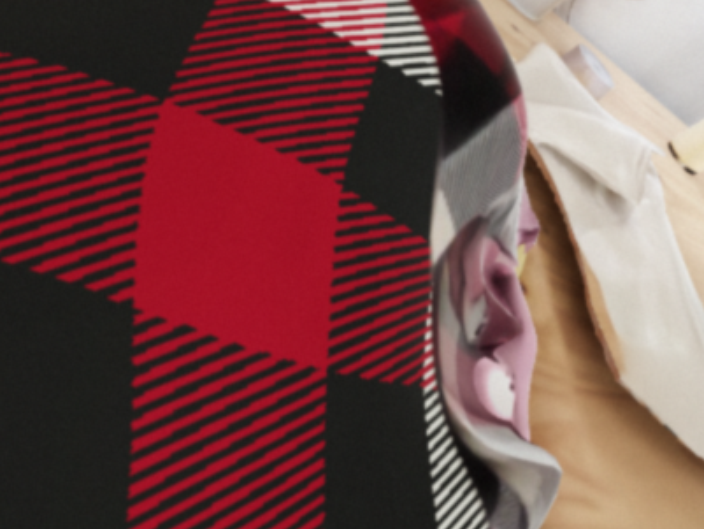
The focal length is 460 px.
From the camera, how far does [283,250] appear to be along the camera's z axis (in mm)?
90

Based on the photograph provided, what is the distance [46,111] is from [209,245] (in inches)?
1.58

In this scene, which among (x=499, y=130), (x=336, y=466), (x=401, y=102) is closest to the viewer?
(x=336, y=466)

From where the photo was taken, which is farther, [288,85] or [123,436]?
[288,85]

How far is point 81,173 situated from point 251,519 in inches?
2.74

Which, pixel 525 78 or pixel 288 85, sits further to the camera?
pixel 525 78

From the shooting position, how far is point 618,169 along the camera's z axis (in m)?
0.326

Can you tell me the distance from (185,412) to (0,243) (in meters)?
0.041

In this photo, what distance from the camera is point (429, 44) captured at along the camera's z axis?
0.132 m

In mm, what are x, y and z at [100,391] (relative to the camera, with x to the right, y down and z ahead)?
(-41, 21, 74)

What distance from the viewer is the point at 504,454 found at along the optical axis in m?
0.141

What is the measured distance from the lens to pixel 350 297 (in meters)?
0.099

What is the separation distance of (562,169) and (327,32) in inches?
9.78

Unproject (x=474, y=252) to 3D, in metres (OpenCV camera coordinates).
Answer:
(0.042, -0.004, 0.158)

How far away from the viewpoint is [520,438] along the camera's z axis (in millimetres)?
155

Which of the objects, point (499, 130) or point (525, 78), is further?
point (525, 78)

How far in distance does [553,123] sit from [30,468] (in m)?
0.346

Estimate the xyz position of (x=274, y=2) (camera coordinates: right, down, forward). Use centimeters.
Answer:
(-1.9, -6.3, 11.4)

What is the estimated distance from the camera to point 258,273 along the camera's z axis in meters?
0.086

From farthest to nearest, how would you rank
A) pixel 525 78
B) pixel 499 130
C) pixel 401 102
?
pixel 525 78, pixel 499 130, pixel 401 102

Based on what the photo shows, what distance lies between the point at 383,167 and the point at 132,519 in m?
0.089

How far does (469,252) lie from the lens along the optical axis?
153mm

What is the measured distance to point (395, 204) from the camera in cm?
11.6
